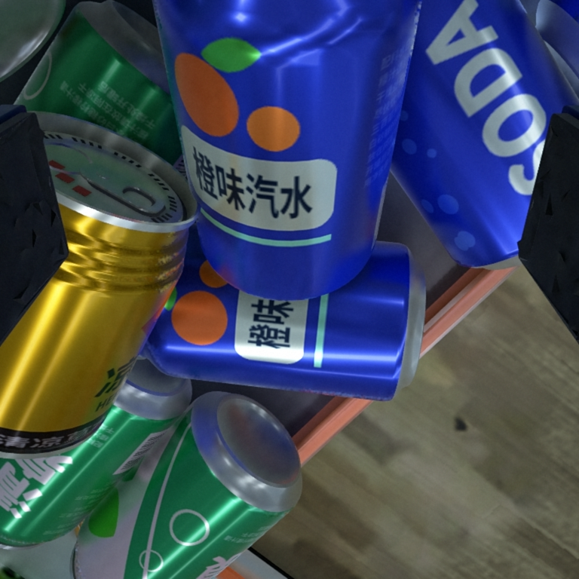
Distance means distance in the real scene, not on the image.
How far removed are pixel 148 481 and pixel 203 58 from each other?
0.609ft

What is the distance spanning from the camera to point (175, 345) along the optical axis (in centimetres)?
21.0

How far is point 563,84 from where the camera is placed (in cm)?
18.0

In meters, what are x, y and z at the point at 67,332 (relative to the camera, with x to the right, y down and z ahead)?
(-0.060, 0.012, 0.151)

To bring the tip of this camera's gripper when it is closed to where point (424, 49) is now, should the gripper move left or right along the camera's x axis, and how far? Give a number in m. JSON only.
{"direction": "right", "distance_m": 0.041}

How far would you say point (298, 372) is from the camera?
8.27 inches

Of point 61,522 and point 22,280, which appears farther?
point 61,522

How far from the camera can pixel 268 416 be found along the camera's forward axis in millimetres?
273

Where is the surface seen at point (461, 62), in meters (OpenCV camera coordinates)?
(0.052, -0.069, 0.168)

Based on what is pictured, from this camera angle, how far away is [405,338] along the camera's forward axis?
20.0cm

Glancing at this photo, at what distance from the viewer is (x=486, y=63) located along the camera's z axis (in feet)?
0.552

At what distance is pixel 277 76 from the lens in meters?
0.120

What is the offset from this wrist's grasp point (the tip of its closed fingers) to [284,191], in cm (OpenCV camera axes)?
(-0.2, -0.9, 5.5)

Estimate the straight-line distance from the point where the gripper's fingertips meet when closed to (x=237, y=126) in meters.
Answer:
0.048

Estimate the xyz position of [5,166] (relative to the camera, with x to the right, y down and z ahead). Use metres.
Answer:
(-0.039, -0.017, 0.077)

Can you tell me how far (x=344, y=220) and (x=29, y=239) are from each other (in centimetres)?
9.8

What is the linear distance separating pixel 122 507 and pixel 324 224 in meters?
0.169

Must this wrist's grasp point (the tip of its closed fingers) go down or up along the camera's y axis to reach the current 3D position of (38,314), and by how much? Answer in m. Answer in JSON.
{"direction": "down", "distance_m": 0.023}

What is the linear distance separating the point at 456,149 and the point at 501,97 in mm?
20

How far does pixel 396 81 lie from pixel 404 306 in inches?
3.44

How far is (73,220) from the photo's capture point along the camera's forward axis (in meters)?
0.138

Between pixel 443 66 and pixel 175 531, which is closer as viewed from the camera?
pixel 443 66

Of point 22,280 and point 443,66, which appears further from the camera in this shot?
point 443,66

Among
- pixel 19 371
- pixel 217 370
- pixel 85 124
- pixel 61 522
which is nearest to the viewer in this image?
pixel 19 371

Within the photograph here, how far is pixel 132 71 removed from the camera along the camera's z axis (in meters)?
0.179

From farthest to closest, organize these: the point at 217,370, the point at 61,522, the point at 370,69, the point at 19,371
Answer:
the point at 61,522 → the point at 217,370 → the point at 19,371 → the point at 370,69
